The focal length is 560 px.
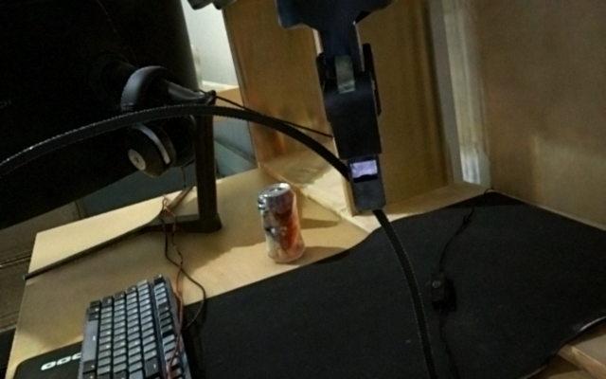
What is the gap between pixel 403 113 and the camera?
1.011 m

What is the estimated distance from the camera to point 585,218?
0.824 m

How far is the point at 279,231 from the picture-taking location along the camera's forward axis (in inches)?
35.94

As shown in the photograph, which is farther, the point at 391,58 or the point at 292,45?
the point at 292,45

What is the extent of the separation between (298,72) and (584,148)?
35.71 inches

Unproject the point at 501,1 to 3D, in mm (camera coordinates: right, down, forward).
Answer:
(302, -286, 856)

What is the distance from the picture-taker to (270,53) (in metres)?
1.515

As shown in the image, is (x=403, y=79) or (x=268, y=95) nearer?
(x=403, y=79)

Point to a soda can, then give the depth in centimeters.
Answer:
[279, 234], 91.4 centimeters

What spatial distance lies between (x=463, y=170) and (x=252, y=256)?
18.32 inches

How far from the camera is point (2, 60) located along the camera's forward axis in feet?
3.224

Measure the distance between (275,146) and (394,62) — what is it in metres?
0.647

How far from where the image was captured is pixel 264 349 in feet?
2.284

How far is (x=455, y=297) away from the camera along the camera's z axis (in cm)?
70.3

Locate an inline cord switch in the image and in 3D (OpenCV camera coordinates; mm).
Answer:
(438, 279), at (174, 114, 720)

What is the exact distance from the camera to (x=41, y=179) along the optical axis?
106.5 centimetres

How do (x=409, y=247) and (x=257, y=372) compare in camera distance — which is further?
(x=409, y=247)

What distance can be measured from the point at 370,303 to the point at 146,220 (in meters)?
0.734

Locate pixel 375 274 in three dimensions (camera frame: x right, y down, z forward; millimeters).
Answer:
(105, 123, 820)
